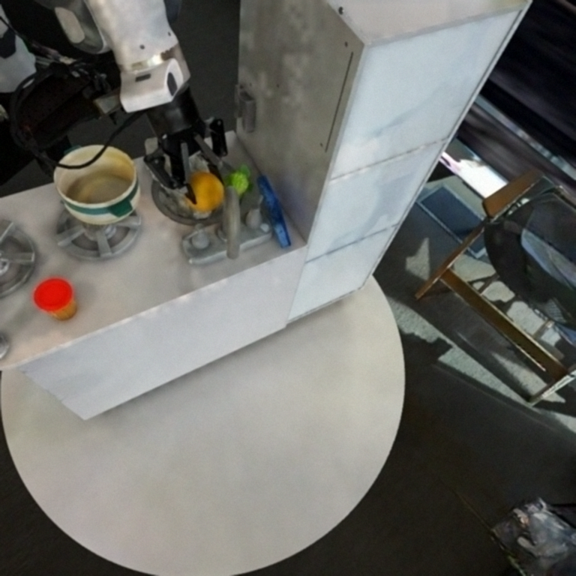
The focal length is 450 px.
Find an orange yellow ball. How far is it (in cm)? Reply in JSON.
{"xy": [203, 181], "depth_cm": 72.9}
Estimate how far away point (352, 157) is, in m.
0.652
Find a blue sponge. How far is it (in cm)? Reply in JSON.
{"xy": [274, 202], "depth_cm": 75.9}
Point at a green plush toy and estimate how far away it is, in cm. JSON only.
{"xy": [237, 179], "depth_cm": 77.7}
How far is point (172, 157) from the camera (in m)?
0.683
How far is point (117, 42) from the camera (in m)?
0.569
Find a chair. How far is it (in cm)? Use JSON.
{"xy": [530, 247], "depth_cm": 145.8}
